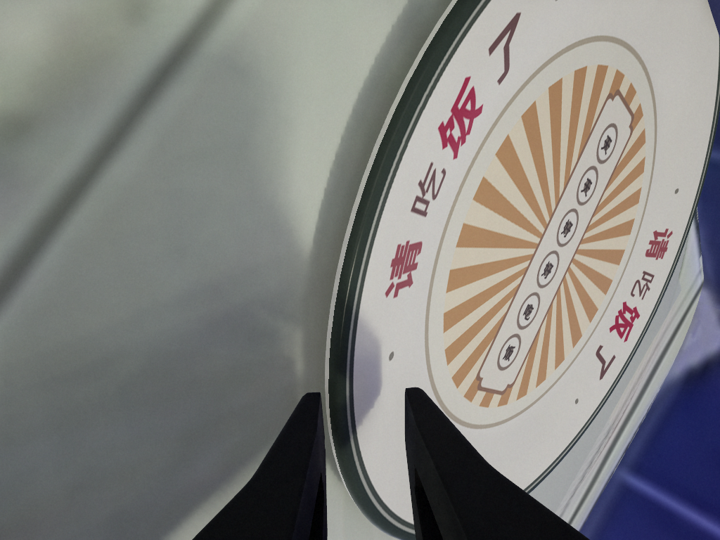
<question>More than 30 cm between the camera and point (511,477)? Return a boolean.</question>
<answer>False</answer>
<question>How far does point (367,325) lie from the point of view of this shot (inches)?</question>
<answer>Roughly 4.6 in.</answer>
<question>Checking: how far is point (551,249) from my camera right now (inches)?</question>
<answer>Roughly 6.8 in.</answer>
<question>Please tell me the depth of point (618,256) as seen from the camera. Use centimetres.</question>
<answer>Roughly 20.9 cm.</answer>
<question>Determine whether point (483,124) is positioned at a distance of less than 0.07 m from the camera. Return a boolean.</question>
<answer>False</answer>
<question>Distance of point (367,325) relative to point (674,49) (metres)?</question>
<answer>Roughly 0.132 m.</answer>
